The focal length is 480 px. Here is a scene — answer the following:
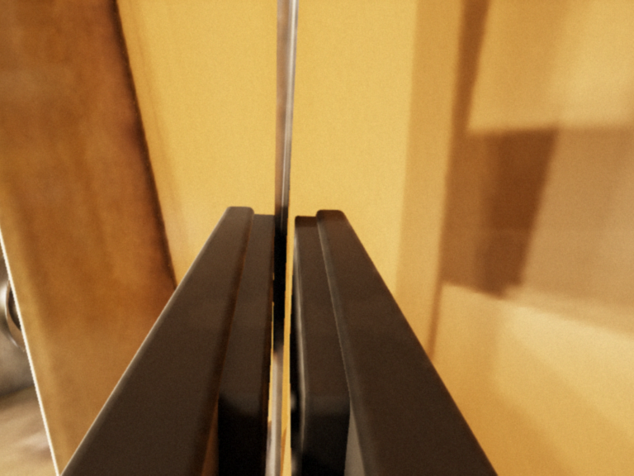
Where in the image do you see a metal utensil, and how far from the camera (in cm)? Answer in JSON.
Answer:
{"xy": [279, 366], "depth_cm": 7.2}

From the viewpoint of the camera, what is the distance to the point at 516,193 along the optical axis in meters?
0.08

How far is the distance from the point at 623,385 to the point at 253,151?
97 millimetres

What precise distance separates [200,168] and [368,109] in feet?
0.25

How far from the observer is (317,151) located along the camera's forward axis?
0.367 ft

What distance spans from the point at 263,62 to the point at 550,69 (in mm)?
71

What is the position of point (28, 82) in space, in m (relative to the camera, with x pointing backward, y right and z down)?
(-0.162, -0.100, -0.054)

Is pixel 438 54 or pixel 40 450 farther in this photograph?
pixel 40 450

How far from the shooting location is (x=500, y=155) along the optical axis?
3.12 inches

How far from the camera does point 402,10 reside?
0.09m

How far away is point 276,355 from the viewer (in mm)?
72

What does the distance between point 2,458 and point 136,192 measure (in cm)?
15.2

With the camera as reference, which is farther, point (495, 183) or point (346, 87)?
point (346, 87)

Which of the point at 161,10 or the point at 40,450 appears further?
the point at 40,450

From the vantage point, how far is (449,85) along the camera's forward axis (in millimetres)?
84

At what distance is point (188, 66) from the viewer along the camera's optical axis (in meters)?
0.15

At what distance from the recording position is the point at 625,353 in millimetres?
71

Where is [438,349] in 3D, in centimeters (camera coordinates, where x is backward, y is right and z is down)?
(-9.7, 2.4, 2.2)
